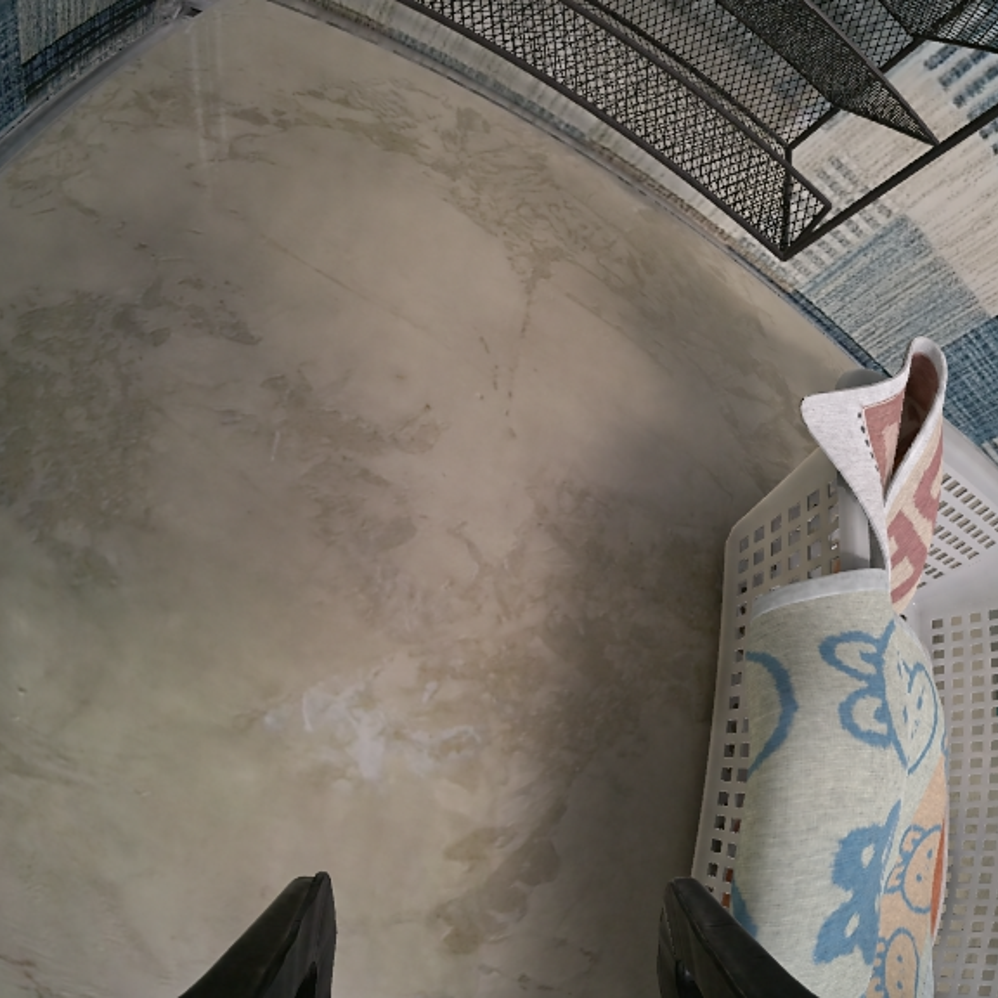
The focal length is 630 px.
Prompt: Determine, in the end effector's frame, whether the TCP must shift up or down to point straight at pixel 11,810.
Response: Down

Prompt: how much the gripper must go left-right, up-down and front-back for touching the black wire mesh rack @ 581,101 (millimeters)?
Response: 38 mm right, 191 mm up, 213 mm forward

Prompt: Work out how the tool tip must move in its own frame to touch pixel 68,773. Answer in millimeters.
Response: 137 mm left, 39 mm down, 61 mm forward

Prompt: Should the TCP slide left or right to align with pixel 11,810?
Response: Left

